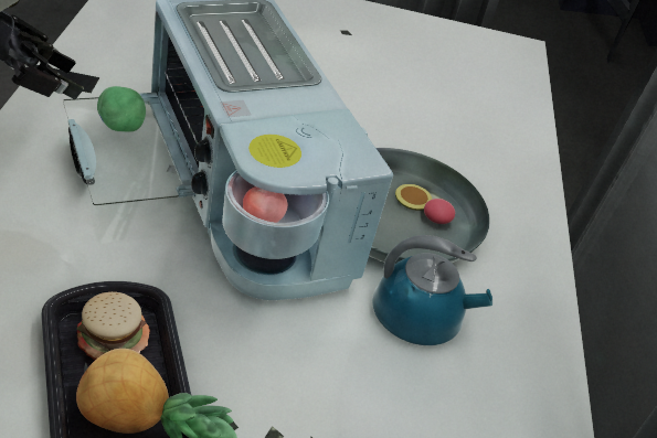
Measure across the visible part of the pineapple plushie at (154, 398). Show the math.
Physical span ≈ 16.2 cm
Endpoints: (80, 380), (230, 417)
Span in pixels = √((230 − 80)² + (417 − 380)²) = 154 px
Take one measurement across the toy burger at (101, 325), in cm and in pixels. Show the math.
Physical span ≈ 8.2 cm
Endpoints: (77, 329), (144, 319)
Span in pixels = √((144 − 77)² + (329 − 319)²) = 68 px
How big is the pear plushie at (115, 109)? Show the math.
Physical span ≈ 7.0 cm
Endpoints: (97, 109), (145, 109)
Span in pixels = 145 − 97 = 48 px
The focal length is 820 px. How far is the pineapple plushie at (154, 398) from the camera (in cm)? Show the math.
Distance = focal length × physical span / span in pixels = 820 × 16.2 / 154 = 86.3 cm
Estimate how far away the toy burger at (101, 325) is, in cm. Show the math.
Distance = focal length × physical span / span in pixels = 820 × 8.2 / 68 = 98.9 cm
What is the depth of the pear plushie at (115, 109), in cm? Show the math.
Distance = focal length × physical span / span in pixels = 820 × 7.0 / 48 = 119.6 cm
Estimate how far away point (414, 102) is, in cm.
149.7
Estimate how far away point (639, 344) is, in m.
1.60
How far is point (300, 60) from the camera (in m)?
1.15
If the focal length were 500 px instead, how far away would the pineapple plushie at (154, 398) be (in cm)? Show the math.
Distance = focal length × physical span / span in pixels = 500 × 16.2 / 154 = 52.6 cm
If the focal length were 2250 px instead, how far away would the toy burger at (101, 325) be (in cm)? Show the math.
Distance = focal length × physical span / span in pixels = 2250 × 8.2 / 68 = 271.3 cm
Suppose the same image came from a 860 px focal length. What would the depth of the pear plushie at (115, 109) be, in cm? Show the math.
Distance = focal length × physical span / span in pixels = 860 × 7.0 / 48 = 125.4 cm
